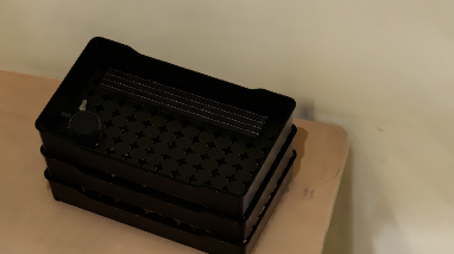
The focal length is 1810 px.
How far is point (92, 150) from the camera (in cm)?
253.3
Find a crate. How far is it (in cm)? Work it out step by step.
Position in the image: (207, 88)
Opposite edges: (59, 86), (273, 161)
Size in pixels = sqrt((273 - 59)^2 + (161 - 86)^2) = 227 px
Actual size: about 33.6 cm
Depth = focal length * actual size / size in pixels = 1810 * 33.6 / 227 = 267.9 cm
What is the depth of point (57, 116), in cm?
261.1
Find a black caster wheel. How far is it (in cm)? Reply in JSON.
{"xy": [84, 121], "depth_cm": 257.9}
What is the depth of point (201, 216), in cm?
253.9
